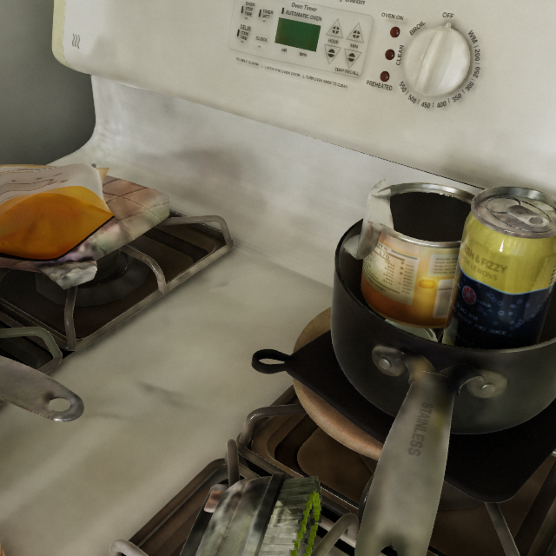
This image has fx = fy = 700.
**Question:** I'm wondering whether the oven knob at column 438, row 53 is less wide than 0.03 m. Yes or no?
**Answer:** No

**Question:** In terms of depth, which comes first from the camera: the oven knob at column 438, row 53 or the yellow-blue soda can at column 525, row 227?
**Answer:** The yellow-blue soda can

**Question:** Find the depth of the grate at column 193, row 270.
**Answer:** 0.684 m

